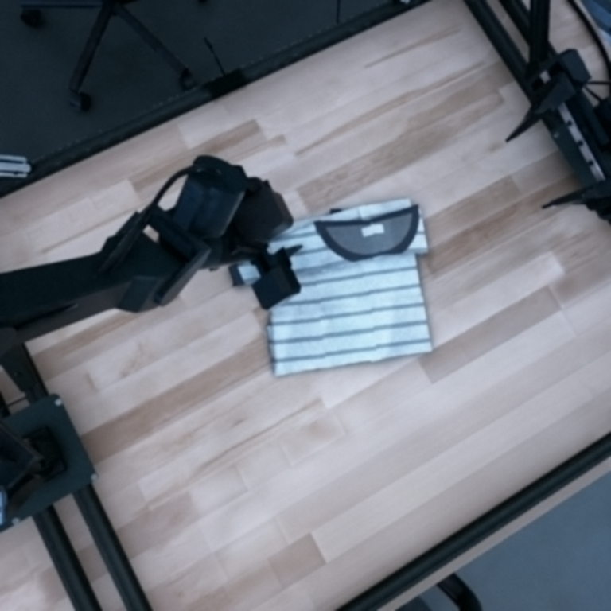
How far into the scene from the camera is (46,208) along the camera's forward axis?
64.2 centimetres

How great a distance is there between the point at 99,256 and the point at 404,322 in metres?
0.41

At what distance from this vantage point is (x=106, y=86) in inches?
58.05

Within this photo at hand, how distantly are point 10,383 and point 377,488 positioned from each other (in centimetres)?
52.4

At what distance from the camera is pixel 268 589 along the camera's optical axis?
0.58 m

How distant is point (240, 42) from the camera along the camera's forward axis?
1.53 meters

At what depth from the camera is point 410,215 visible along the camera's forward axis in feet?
2.13

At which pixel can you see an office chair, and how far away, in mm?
(75, 98), 1405 mm

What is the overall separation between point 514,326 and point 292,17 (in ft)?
4.69

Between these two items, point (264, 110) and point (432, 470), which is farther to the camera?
point (264, 110)

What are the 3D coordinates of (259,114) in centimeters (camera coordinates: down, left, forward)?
(-29.6, 7.1, 68.5)

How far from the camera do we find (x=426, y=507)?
611 mm

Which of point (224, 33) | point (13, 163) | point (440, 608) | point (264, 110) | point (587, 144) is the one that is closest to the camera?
point (587, 144)

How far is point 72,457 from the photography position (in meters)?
0.57

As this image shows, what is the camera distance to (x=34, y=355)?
0.61m

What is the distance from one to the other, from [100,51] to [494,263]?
150.8 centimetres

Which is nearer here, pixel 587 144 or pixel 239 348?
pixel 587 144

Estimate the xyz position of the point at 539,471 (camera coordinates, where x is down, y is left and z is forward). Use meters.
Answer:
(0.237, -0.333, 0.629)
